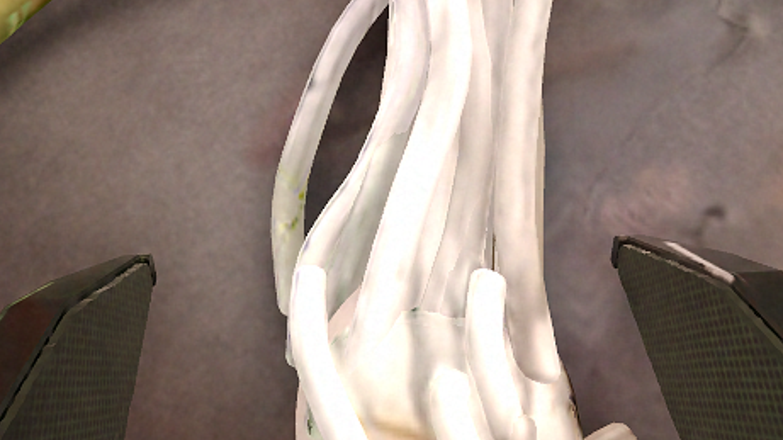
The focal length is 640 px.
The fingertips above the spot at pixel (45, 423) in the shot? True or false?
True.
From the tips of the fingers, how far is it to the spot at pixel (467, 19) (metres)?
0.042
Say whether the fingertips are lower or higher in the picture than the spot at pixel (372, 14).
Lower.
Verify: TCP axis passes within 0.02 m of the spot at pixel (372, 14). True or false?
False.
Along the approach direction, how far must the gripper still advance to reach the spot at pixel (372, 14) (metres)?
0.043
